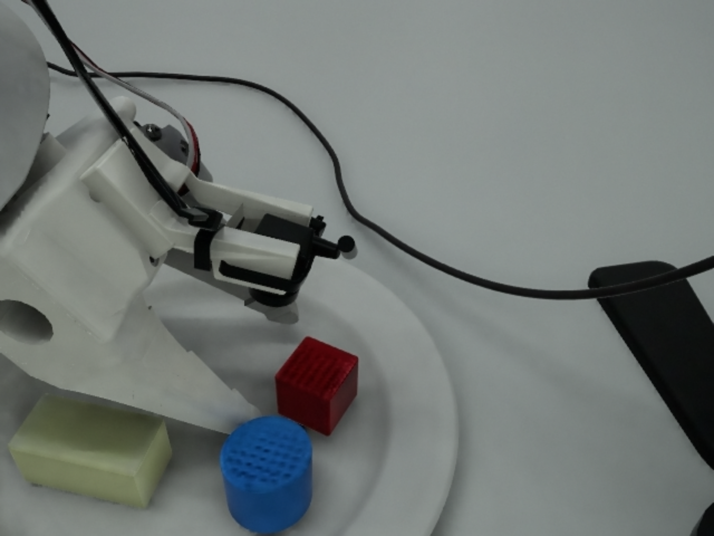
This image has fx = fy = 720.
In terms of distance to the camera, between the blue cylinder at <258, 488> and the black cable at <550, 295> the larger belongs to the black cable.
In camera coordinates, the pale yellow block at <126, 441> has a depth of 20.8 centimetres.
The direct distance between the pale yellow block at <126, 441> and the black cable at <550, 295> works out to 13.6 centimetres.
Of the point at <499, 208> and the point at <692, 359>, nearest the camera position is the point at <692, 359>.
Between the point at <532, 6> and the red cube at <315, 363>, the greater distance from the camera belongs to the point at <532, 6>.
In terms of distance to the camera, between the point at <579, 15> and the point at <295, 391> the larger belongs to the point at <579, 15>.
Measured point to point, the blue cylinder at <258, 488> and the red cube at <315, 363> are 4.8 centimetres apart.
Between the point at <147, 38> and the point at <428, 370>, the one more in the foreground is the point at <428, 370>.
